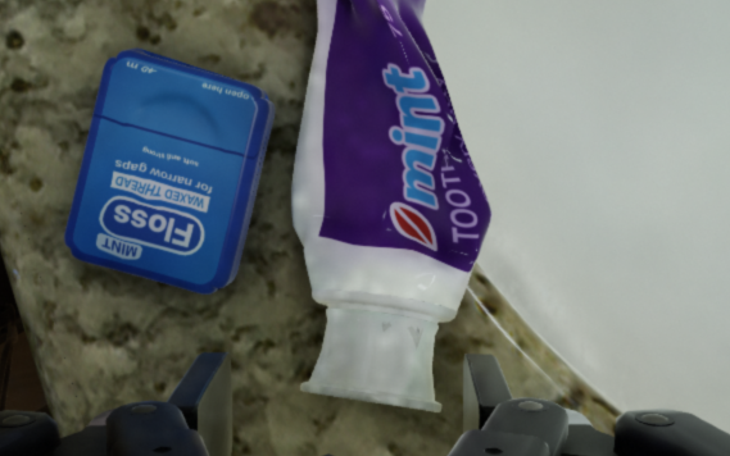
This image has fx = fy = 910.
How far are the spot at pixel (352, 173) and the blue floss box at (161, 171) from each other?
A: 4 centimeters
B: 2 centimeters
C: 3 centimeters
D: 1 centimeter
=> A
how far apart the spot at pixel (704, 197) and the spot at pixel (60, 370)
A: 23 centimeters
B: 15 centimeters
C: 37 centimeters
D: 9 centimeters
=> A
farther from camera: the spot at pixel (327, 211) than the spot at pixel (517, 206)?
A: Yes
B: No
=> B
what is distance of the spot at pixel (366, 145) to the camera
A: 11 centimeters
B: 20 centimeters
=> B
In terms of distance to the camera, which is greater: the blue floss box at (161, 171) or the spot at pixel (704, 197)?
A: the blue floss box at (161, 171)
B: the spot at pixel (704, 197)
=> B
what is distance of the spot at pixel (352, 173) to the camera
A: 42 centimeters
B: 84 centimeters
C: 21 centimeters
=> C
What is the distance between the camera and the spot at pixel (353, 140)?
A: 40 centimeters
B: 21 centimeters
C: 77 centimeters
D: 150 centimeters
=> B
